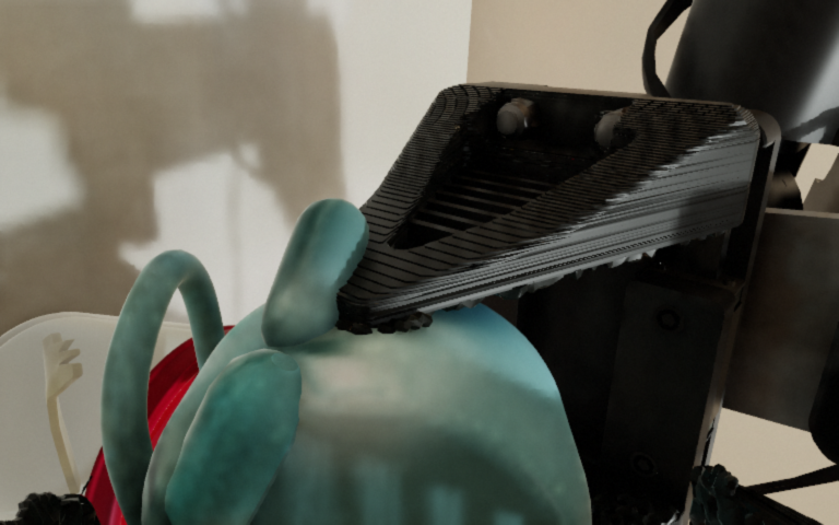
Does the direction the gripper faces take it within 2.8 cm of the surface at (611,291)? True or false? False
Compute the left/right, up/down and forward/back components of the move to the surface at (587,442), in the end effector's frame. 4.9 cm right, 3.2 cm down, 5.7 cm forward
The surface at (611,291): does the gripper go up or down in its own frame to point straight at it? Up
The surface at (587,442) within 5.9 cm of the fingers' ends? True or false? False
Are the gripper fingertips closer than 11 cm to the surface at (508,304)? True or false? True
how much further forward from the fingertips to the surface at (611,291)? ~5.7 cm
